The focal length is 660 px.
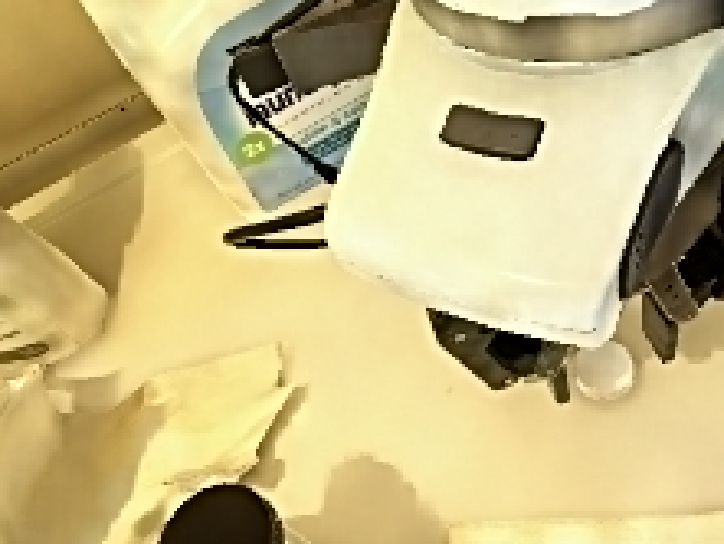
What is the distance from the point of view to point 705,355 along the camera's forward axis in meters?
0.35

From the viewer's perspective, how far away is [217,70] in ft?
1.31

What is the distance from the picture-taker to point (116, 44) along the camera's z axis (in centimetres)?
39.3

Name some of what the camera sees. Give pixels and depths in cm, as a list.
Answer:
- crumpled off-white sheet (158, 457): 42.5 cm
- small white screw cap (591, 375): 35.7 cm

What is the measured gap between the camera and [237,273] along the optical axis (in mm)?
497

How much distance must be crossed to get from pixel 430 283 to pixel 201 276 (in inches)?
15.69

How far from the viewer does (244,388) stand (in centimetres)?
43.2

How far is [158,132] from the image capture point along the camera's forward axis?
0.62m

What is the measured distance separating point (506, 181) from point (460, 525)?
267 mm

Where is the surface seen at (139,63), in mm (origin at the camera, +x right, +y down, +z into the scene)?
(-125, -121, 392)

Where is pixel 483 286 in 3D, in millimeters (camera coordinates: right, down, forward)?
(23, 2, 122)

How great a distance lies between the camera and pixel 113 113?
726 millimetres

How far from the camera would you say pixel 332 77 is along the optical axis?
22.8 centimetres

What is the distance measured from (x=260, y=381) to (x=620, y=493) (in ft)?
0.73
